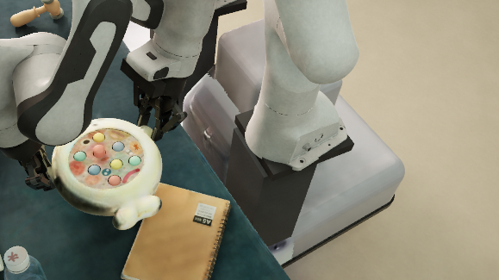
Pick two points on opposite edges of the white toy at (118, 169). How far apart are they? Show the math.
Real size ~ 19.3 cm
Opposite edges: (63, 198), (158, 149)
Apparent size = sqrt((158 - 63)**2 + (198 - 149)**2) = 107 px
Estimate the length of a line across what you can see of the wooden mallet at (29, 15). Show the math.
Real size ~ 12.1 cm
Opposite edges: (12, 24), (58, 1)
Apparent size = sqrt((58 - 12)**2 + (24 - 1)**2) = 51 px
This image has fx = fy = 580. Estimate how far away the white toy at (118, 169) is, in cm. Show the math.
Distance = focal length * real size / apparent size = 580 * 19.3 / 107 = 104.6 cm
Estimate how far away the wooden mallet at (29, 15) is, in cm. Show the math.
Distance = focal length * real size / apparent size = 580 * 12.1 / 51 = 137.6 cm
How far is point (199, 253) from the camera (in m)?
1.073
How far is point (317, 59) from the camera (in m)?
0.900
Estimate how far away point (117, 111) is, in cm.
127.4
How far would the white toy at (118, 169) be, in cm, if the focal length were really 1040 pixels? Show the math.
Distance = focal length * real size / apparent size = 1040 * 19.3 / 107 = 187.6 cm
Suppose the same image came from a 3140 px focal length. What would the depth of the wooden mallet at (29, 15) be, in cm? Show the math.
Distance = focal length * real size / apparent size = 3140 * 12.1 / 51 = 745.0 cm
